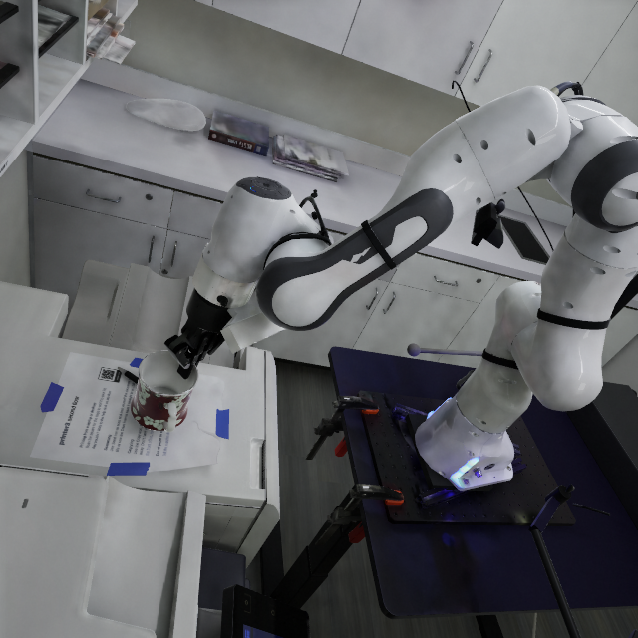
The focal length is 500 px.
- The red cup at x=160, y=407 is how far from the point at x=331, y=541?
- ~67.4 cm
- Farther one, the red cup at x=160, y=407 or the drawer at x=447, y=279?
- The drawer is further away.
- How far does the point at x=154, y=478 lie from the point of view of this shot?
- 78.7 cm or so.
- The point at x=30, y=406 closer than the point at x=118, y=351? True or false?
- true
- Give me the range from the camera to the point at x=331, y=541.
- 123.9 cm or so.
- need distance the drawer at x=447, y=279 to the point at x=54, y=245
- I'd say 153.0 cm.
